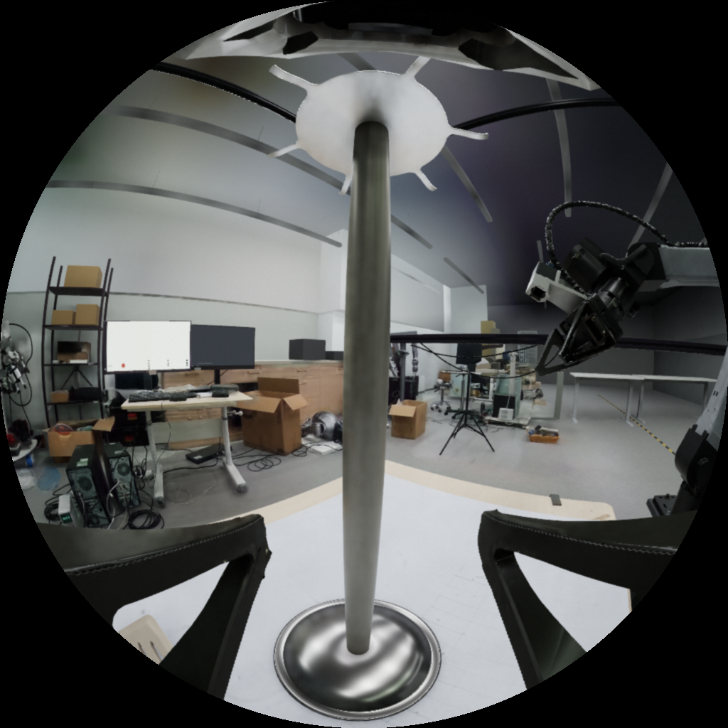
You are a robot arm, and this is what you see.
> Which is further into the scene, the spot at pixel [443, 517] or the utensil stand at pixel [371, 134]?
The spot at pixel [443, 517]
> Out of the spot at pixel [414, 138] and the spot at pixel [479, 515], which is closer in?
The spot at pixel [414, 138]
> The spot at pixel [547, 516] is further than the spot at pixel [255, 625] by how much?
Approximately 0.160 m
